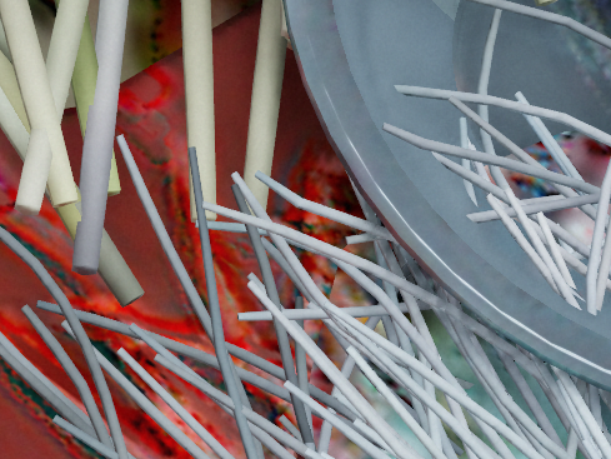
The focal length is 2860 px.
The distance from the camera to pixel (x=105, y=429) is 51 cm.
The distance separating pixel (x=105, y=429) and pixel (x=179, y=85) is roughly 8 cm.
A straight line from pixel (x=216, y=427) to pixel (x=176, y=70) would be 7 cm long.
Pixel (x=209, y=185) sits 54 cm from the camera.
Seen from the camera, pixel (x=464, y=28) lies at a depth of 58 cm.
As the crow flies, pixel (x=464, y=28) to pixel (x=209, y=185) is 7 cm.
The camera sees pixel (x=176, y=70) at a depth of 56 cm.
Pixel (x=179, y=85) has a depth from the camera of 56 cm.
